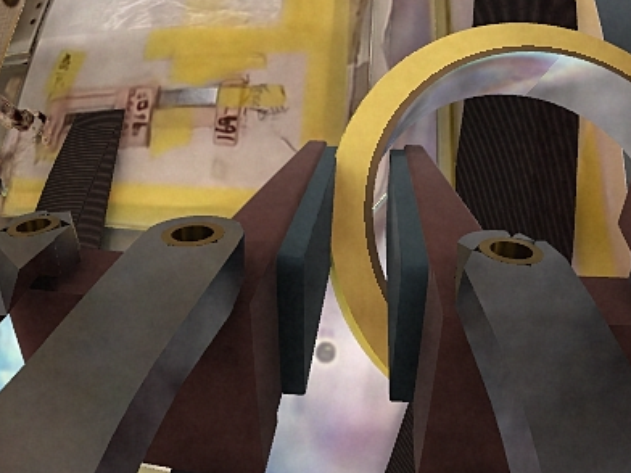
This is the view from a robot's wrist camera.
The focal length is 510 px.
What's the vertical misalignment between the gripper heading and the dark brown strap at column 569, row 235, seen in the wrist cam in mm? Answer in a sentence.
To bring the jaws onto the dark brown strap at column 569, row 235 vertically in the wrist view, the gripper should travel 66 millimeters down.

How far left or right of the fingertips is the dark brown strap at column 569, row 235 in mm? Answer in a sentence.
The TCP must translate sideways to align with the dark brown strap at column 569, row 235, by 111 millimeters to the right.

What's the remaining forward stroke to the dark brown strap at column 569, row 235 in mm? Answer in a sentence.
Ignoring sideways offset, the dark brown strap at column 569, row 235 is ahead of the fingertips along the tool axis by 146 millimeters.

